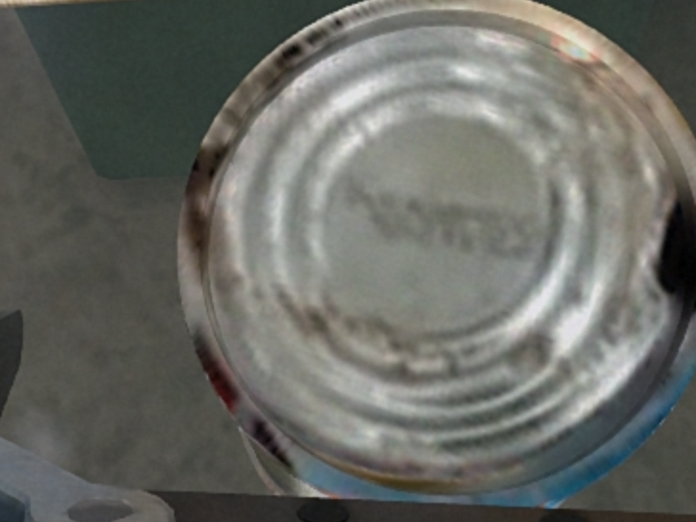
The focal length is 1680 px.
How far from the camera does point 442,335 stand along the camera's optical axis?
243mm

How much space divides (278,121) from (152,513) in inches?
5.25

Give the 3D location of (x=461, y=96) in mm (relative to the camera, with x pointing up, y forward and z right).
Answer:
(25, 251, 17)

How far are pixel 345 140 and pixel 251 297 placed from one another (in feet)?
0.090

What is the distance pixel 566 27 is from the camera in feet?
0.819

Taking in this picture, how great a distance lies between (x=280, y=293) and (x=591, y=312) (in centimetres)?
4.5

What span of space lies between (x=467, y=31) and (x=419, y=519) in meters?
0.127

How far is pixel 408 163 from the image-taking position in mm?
249

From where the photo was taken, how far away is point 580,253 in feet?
0.805

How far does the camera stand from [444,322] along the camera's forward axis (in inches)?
9.58

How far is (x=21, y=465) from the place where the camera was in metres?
0.131

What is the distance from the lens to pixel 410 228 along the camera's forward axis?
0.247 metres

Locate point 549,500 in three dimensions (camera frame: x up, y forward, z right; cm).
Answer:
(-3.3, 23.4, 2.8)

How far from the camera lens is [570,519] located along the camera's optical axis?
0.141m

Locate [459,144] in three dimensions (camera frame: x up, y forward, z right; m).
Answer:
(0.017, 0.249, 0.017)

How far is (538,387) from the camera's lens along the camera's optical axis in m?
0.241
